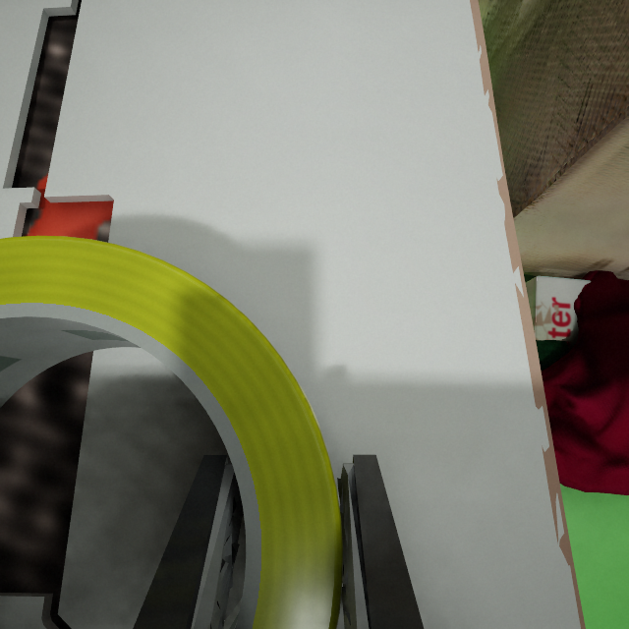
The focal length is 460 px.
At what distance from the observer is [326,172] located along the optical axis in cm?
15.7

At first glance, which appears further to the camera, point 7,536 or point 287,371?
point 7,536

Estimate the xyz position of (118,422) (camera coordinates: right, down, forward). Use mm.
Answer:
(-57, 31, 135)

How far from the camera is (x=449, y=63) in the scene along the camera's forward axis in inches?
6.60

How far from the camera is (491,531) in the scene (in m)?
0.121

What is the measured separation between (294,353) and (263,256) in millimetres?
34

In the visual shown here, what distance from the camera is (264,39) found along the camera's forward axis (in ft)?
0.577

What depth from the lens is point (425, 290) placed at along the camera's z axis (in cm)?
14.2

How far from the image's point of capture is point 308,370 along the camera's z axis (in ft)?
0.449

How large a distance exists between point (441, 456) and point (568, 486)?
29.6 centimetres

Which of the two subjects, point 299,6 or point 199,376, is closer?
point 199,376

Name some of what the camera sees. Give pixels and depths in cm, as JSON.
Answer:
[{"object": "yellow tape roll", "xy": [283, 507], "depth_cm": 7.5}]

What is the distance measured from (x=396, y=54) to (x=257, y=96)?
5.3 cm

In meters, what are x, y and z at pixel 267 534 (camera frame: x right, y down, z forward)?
(-0.008, 0.035, 0.074)

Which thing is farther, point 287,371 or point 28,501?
point 28,501

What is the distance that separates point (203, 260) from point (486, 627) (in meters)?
0.128

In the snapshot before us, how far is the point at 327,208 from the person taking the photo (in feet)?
0.501

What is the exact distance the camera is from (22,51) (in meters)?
0.181
